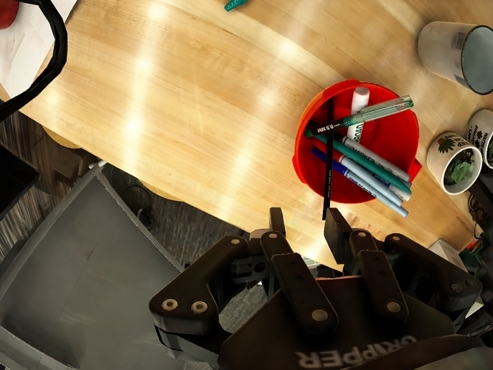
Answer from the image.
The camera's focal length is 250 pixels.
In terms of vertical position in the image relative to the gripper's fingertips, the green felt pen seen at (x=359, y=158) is further up.
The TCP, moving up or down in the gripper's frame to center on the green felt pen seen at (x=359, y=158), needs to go 20 mm up.
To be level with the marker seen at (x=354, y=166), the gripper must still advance 109 mm.
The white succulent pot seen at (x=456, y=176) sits 286 mm from the gripper's fingertips.
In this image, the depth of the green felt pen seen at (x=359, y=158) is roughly 255 mm.
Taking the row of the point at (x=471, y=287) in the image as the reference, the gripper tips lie above it.
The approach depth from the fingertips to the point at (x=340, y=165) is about 123 mm.
